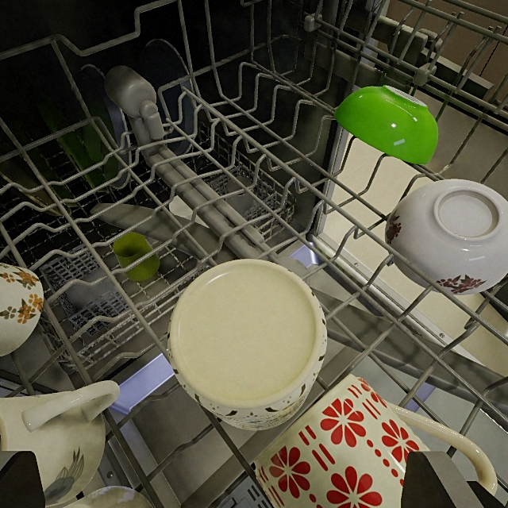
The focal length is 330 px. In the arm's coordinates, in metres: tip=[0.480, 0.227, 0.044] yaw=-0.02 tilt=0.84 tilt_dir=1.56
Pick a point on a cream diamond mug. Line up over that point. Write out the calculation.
Cream diamond mug: pixel (241, 362)
Where the gripper would land: (244, 465)
Offset right in the picture: about 0.000 m
Offset up in the picture: about 0.039 m
Picture right, in the arm's axes = (cos(yaw), sin(yaw)) = (cos(-0.02), sin(-0.02)) = (1.000, -0.020)
Picture up, in the arm's axes = (-sin(yaw), cos(yaw)) = (0.020, 1.000)
Move = offset right * picture right + offset up * picture up = 0.000 * (1.000, -0.020) + 0.039 * (0.020, 1.000) = (0.001, 0.039) m
New position = tip + move = (0.480, 0.227) + (0.001, 0.039) = (0.481, 0.266) m
Length of the move = sqrt(0.001^2 + 0.039^2) = 0.039 m
Lined up already (within 0.02 m)? 0.039 >= 0.02, so no
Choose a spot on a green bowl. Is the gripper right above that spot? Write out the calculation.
Green bowl: pixel (382, 118)
Where the gripper would land: (244, 465)
Offset right in the picture: about 0.119 m
Offset up in the picture: about 0.259 m
Picture right, in the arm's axes = (cos(yaw), sin(yaw)) = (cos(-0.02), sin(-0.02)) = (1.000, -0.020)
Picture up, in the arm's axes = (-sin(yaw), cos(yaw)) = (0.020, 1.000)
Move = offset right * picture right + offset up * picture up = 0.119 * (1.000, -0.020) + 0.259 * (0.020, 1.000) = (0.124, 0.257) m
New position = tip + move = (0.480, 0.227) + (0.124, 0.257) = (0.604, 0.484) m
Length of the move = sqrt(0.124^2 + 0.257^2) = 0.285 m
Lined up (within 0.02 m)? 0.285 >= 0.02, so no
